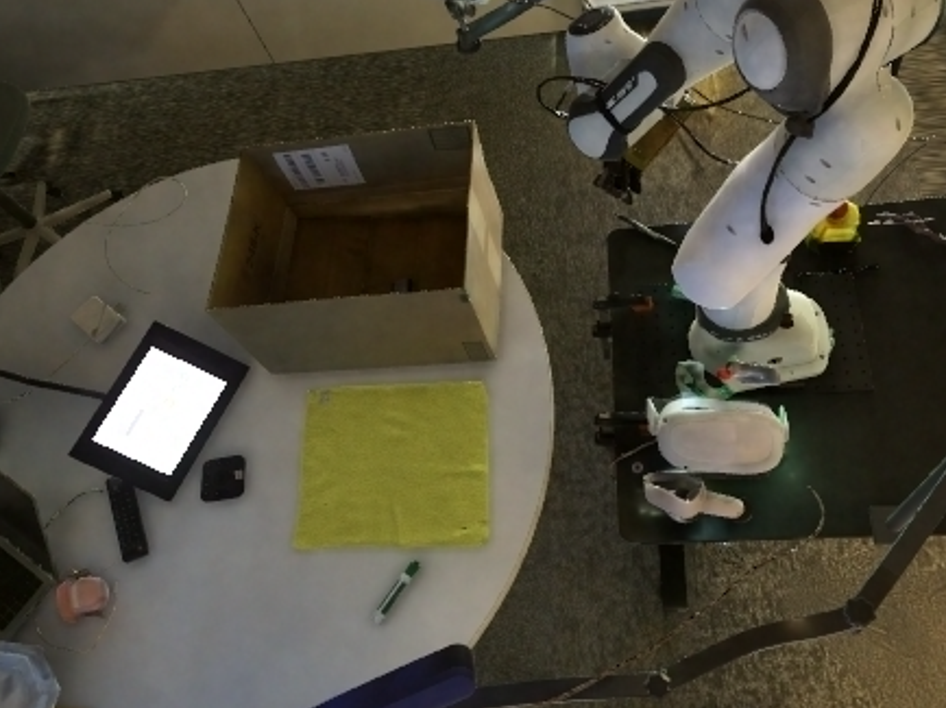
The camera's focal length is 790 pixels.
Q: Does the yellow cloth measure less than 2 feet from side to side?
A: yes
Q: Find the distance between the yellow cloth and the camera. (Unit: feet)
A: around 5 feet
